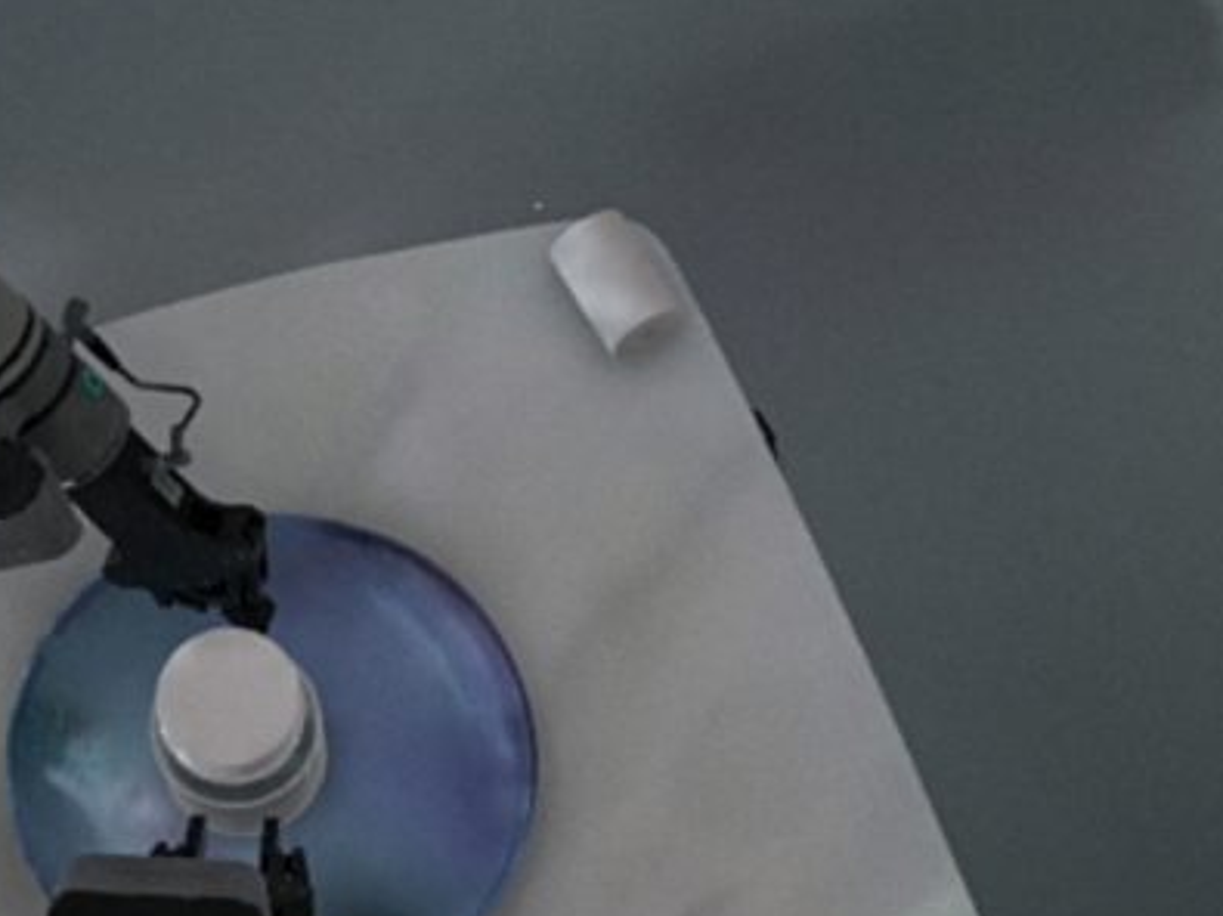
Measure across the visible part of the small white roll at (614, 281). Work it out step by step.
Real span ~ 7.0 cm
Opposite edges: (578, 223), (653, 343)
Apparent span = sqrt((653 - 578)**2 + (343 - 223)**2) = 142 px
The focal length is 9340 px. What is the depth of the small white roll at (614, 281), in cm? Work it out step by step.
Distance = focal length * real span / apparent span = 9340 * 7.0 / 142 = 460.4 cm
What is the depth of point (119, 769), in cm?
448.0
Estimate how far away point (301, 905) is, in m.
4.364
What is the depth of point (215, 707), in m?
4.387
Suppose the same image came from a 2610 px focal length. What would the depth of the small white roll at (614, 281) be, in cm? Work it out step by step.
Distance = focal length * real span / apparent span = 2610 * 7.0 / 142 = 128.7 cm
